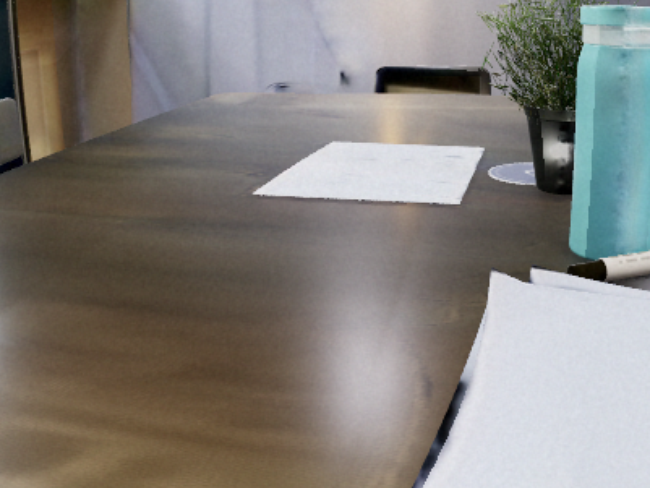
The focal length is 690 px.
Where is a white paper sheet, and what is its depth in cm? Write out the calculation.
Position in the image: (312, 174)
Opposite edges: (288, 168), (471, 175)
Size in the image = sqrt((471 - 288)^2 + (175 - 168)^2) = 183 px
Actual size: about 22.2 cm
Distance from the camera = focal length * actual size / size in the image = 690 * 22.2 / 183 = 83.7 cm
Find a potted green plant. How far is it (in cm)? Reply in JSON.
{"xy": [548, 141], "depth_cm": 68.2}
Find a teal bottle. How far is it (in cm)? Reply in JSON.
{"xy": [615, 149], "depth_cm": 48.1}
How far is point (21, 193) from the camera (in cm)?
76.7
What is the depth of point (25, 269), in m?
0.531
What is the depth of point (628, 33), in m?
0.460
